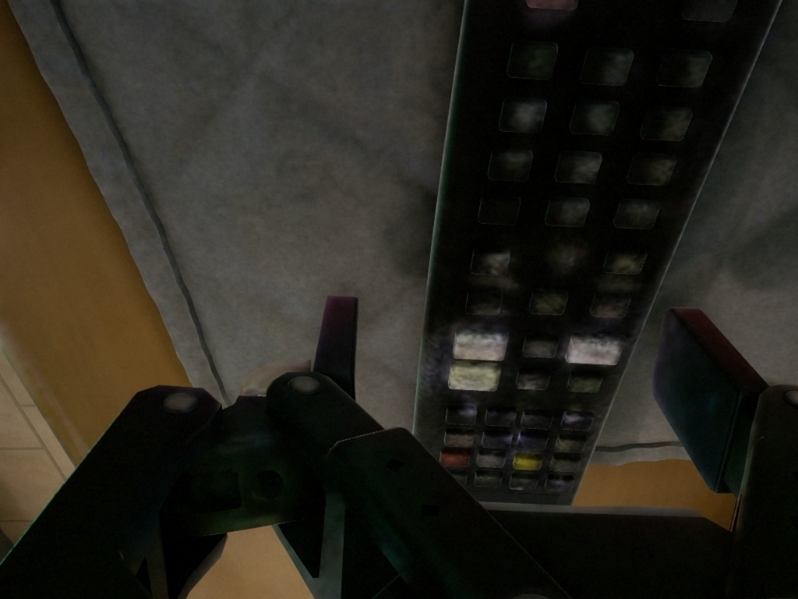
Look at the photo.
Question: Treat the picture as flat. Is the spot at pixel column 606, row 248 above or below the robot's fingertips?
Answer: above

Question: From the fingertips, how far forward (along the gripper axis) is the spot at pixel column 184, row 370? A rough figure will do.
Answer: approximately 3 cm

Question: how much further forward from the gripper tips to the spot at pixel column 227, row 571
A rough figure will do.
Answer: approximately 8 cm

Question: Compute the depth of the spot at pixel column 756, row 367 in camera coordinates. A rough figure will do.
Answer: approximately 20 cm

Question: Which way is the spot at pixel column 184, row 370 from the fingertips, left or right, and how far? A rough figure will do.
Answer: left by 8 cm

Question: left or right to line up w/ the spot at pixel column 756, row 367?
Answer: right

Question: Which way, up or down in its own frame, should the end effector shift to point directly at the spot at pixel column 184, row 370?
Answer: down

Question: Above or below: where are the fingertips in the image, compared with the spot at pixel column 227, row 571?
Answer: above

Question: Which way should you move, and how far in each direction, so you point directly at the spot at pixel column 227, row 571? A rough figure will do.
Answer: left by 9 cm, down by 14 cm

